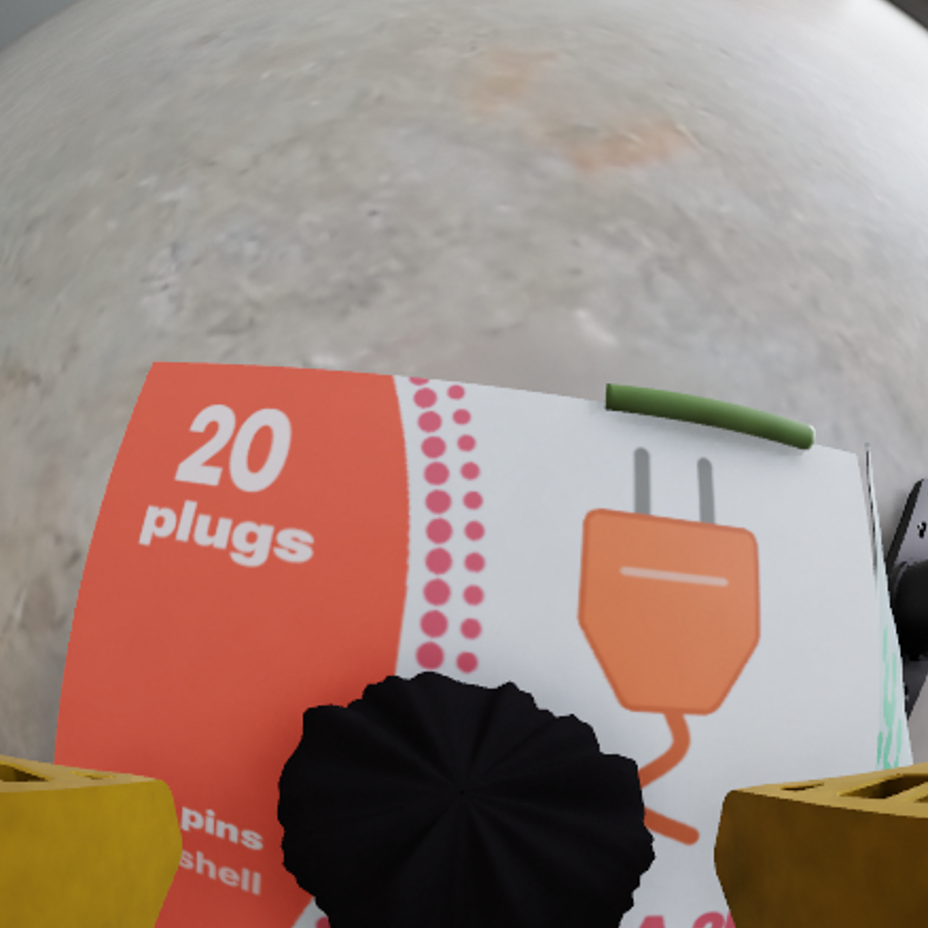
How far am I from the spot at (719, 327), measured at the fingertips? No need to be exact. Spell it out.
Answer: fifteen inches
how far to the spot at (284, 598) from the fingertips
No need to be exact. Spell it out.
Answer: two inches
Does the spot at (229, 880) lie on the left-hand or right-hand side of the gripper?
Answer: left
